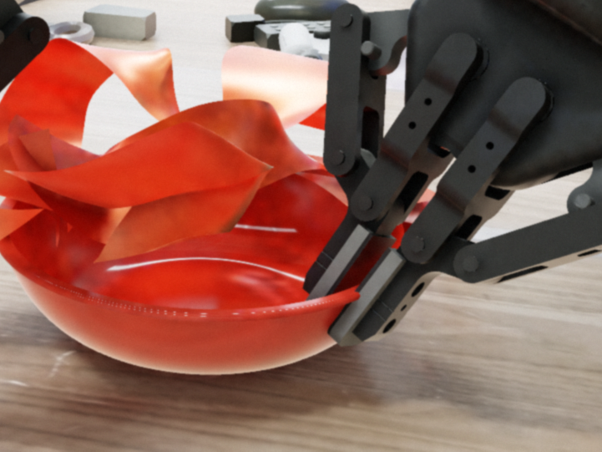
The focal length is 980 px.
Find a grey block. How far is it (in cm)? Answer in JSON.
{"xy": [113, 19], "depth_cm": 103.0}
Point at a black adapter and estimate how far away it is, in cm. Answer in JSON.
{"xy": [237, 33], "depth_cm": 103.4}
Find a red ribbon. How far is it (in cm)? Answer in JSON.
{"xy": [165, 176], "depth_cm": 32.3}
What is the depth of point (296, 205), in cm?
44.5
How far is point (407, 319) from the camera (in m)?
0.407
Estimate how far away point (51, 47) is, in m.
0.435
